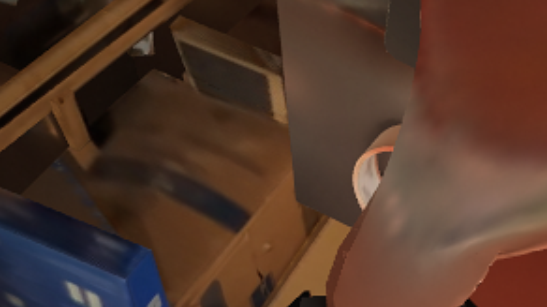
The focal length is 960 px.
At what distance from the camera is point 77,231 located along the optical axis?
132.1cm

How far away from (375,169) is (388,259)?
0.498m

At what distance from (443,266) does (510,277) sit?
0.241 feet

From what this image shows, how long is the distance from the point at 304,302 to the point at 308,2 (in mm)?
445

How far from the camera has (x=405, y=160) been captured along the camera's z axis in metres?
0.131

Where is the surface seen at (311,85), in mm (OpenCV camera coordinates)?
(24, -42, 600)

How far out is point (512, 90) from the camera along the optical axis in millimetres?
137

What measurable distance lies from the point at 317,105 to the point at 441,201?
48.9cm

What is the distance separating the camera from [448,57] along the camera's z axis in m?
0.147

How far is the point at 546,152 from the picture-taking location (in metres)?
0.125

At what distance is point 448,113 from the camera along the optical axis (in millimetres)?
137

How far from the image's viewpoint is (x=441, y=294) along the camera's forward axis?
112mm

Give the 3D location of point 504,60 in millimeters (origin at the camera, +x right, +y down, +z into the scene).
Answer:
(35, -14, 142)

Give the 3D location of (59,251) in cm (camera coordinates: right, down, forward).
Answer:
(-27.4, 12.7, 129.6)

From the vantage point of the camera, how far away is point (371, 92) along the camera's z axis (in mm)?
569

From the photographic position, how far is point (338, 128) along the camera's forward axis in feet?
2.013
